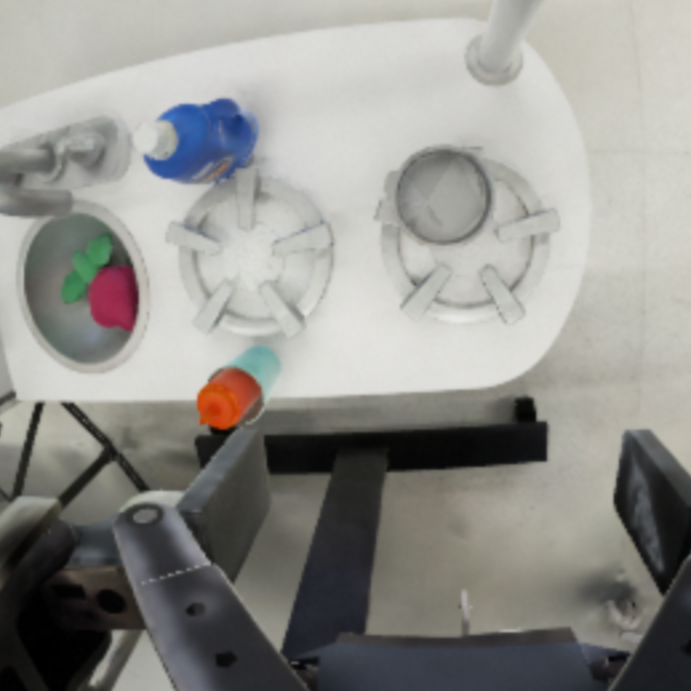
1. Estimate the camera's range to the spot at 36,550.
71 mm.
2. Estimate the camera's range to the teal container seen at 257,358.
417 mm.
3. Estimate the camera's range to the gray sink bowl seen at 57,236.
480 mm.
4. Estimate the camera's range to the blue bottle seen at 230,142.
355 mm.
5. Estimate the camera's range to the pink toy seen at 108,286.
478 mm.
6. Estimate the camera's range to the spot at 244,452.
111 mm.
7. dist the spot at 129,601 to the teal container seen at 257,358?
341 mm.
